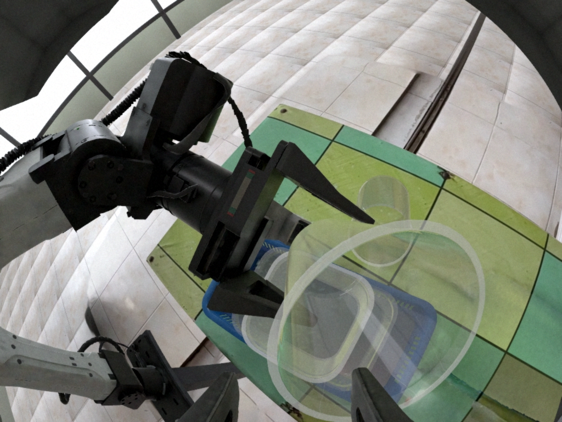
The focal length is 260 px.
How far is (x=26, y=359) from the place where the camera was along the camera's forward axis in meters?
0.15

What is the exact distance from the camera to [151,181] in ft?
0.65

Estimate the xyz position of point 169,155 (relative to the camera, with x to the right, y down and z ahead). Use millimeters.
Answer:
(-93, -46, 202)

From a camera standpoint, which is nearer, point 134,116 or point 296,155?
point 296,155

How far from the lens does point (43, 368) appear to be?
0.542 feet

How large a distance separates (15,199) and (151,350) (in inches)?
16.51

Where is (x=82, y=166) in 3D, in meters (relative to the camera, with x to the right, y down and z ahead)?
(-0.128, -0.028, 0.133)

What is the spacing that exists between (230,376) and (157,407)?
1.524 feet

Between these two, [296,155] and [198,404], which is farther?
[296,155]

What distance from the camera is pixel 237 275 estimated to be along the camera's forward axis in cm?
20.9

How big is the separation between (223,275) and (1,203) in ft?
0.57

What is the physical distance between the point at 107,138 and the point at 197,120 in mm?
75

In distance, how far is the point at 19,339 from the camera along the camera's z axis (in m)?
0.16

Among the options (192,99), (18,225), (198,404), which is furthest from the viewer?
(192,99)

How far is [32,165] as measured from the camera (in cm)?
11.8

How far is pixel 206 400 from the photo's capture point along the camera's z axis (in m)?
0.06

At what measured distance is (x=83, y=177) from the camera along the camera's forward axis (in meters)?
0.14
